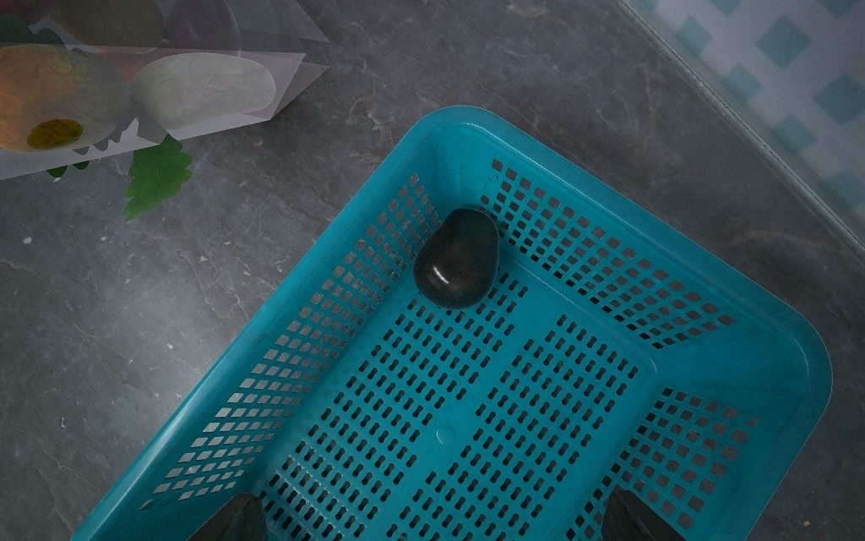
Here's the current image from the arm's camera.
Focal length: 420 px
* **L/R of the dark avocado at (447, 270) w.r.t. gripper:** right
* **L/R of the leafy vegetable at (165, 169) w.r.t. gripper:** left
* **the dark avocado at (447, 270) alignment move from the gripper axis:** right 0.011 m, down 0.024 m
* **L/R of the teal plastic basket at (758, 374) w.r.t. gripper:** right
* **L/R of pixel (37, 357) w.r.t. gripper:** left
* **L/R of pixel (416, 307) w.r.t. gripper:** left
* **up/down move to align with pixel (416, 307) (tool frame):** down 0.072 m
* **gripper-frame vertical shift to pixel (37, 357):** down 0.121 m
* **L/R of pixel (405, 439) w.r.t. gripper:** left
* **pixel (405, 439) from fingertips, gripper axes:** left 0.019 m, down 0.153 m, forward 0.174 m
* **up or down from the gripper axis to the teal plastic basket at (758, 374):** down
